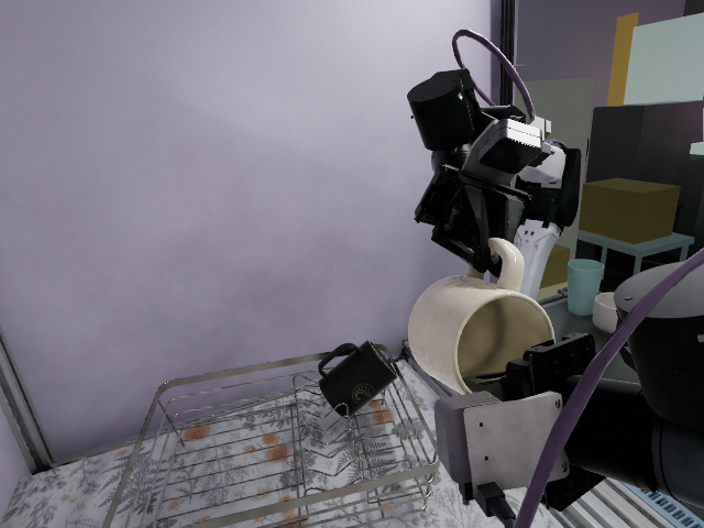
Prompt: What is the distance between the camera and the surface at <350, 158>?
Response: Seen from the camera, the surface at <350, 158> lies at a depth of 84.8 cm.

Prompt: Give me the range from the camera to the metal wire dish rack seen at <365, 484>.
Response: The distance from the camera to the metal wire dish rack seen at <365, 484> is 50.8 cm.

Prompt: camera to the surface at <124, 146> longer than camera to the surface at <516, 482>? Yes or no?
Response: yes

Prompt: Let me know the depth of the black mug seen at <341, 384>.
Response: The black mug seen at <341, 384> has a depth from the camera of 69.8 cm.

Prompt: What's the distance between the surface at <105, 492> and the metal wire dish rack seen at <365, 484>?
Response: The metal wire dish rack seen at <365, 484> lies at a distance from the surface at <105, 492> of about 44.4 cm.

